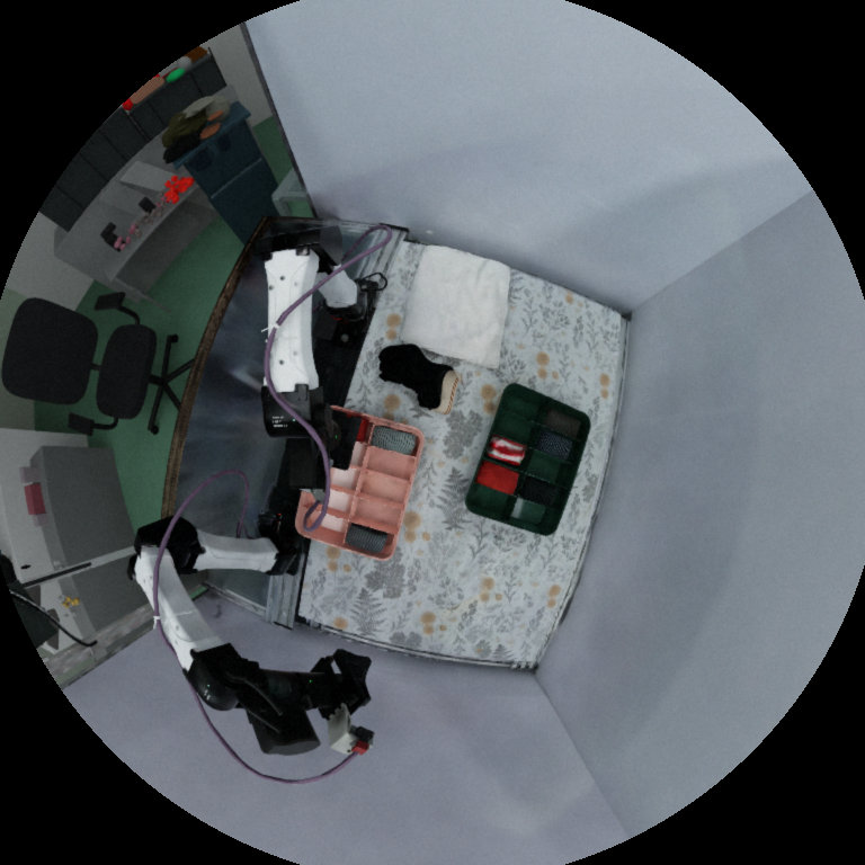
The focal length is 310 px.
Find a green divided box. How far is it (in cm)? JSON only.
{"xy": [507, 419], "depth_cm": 76.4}
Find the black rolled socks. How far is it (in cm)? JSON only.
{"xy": [544, 493], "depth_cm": 69.7}
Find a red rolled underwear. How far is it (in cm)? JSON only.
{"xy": [493, 478], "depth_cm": 68.5}
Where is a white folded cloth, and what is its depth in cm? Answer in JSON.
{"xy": [464, 301], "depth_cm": 75.8}
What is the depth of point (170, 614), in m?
0.244
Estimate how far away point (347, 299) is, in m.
0.571
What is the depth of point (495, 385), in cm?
77.0
